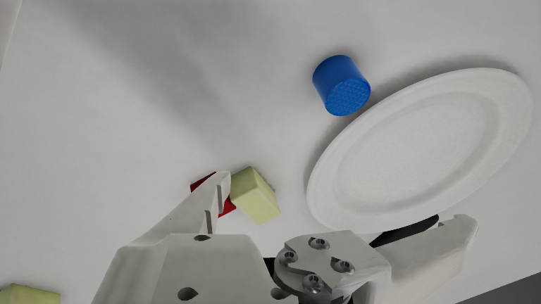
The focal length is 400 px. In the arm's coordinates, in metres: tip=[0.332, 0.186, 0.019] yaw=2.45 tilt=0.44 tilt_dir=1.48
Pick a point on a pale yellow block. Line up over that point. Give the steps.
Pale yellow block: at (253, 203)
Going straight down, the gripper lands at: (236, 96)
Gap right in the image ~ 0.003 m
Gap up in the image ~ -0.074 m
Image right, in the arm's axes = (cos(yaw), sin(yaw)) = (cos(2.45), sin(2.45)) = (-0.770, 0.638)
Image up, in the arm's axes = (-sin(yaw), cos(yaw)) = (-0.638, -0.770)
Move = gap right * image right + gap up * image up = 0.003 * (-0.770, 0.638) + (-0.074) * (-0.638, -0.770) = (0.045, 0.059) m
Target = tip + move = (0.332, 0.186) + (0.045, 0.059) = (0.377, 0.245) m
Distance to move = sqrt(0.045**2 + 0.059**2) = 0.074 m
Lined up to begin with (within 0.02 m)? 0.074 >= 0.02, so no
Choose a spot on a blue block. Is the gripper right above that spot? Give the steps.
Blue block: at (343, 100)
Going straight down, the gripper lands at: (236, 96)
Gap right in the image ~ 0.054 m
Gap up in the image ~ 0.004 m
Image right, in the arm's axes = (cos(yaw), sin(yaw)) = (cos(2.45), sin(2.45)) = (-0.770, 0.638)
Image up, in the arm's axes = (-sin(yaw), cos(yaw)) = (-0.638, -0.770)
Move = gap right * image right + gap up * image up = 0.054 * (-0.770, 0.638) + 0.004 * (-0.638, -0.770) = (-0.044, 0.031) m
Target = tip + move = (0.332, 0.186) + (-0.044, 0.031) = (0.288, 0.217) m
Distance to move = sqrt((-0.044)**2 + 0.031**2) = 0.054 m
Lined up (within 0.02 m)? 0.054 >= 0.02, so no
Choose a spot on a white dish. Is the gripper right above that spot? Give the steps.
White dish: at (388, 174)
Going straight down, the gripper lands at: (236, 96)
Gap right in the image ~ 0.114 m
Gap up in the image ~ -0.100 m
Image right, in the arm's axes = (cos(yaw), sin(yaw)) = (cos(2.45), sin(2.45)) = (-0.770, 0.638)
Image up, in the arm's axes = (-sin(yaw), cos(yaw)) = (-0.638, -0.770)
Move = gap right * image right + gap up * image up = 0.114 * (-0.770, 0.638) + (-0.100) * (-0.638, -0.770) = (-0.024, 0.150) m
Target = tip + move = (0.332, 0.186) + (-0.024, 0.150) = (0.308, 0.336) m
Distance to move = sqrt((-0.024)**2 + 0.150**2) = 0.152 m
Lined up (within 0.02 m)? 0.152 >= 0.02, so no
